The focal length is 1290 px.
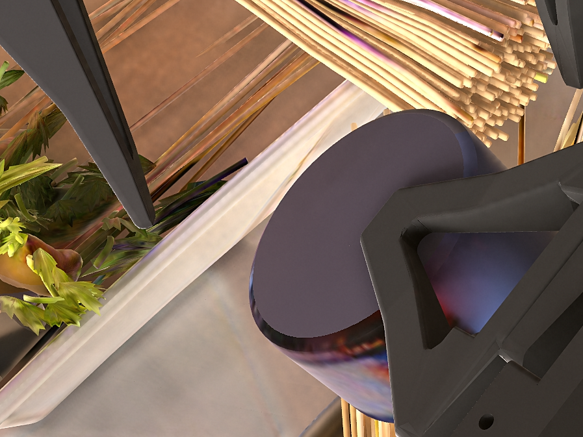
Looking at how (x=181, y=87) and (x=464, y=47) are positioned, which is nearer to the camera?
(x=464, y=47)

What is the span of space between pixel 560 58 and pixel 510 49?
176 millimetres

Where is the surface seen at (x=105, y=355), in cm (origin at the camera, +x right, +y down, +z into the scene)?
(-7.2, 5.3, 50.2)

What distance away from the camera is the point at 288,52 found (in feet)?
1.819

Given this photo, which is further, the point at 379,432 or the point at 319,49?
the point at 319,49

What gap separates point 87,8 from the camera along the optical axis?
635mm

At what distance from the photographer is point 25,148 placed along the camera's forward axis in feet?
1.690

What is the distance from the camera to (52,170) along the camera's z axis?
548 millimetres

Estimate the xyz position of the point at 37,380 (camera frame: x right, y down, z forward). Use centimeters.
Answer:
(-8.5, 5.4, 42.9)

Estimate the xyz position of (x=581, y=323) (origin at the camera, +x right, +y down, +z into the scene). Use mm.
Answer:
(45, 16, 200)

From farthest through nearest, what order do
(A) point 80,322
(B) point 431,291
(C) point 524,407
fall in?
(A) point 80,322
(B) point 431,291
(C) point 524,407

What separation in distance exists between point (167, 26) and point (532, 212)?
0.398 metres

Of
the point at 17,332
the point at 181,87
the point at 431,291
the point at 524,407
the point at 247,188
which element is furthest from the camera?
the point at 181,87

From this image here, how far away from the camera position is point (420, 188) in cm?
26.5

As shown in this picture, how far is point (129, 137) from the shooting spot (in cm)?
29.3

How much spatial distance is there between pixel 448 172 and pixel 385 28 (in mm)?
213

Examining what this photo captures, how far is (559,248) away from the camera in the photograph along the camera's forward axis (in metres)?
0.203

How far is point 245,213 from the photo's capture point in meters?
0.514

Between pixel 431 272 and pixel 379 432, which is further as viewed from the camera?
pixel 379 432

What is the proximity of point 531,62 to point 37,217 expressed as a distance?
20.1 cm

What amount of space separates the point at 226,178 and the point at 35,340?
0.106 meters

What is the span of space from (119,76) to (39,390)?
18.1 cm

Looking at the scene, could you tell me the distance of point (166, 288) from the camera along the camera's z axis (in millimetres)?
503
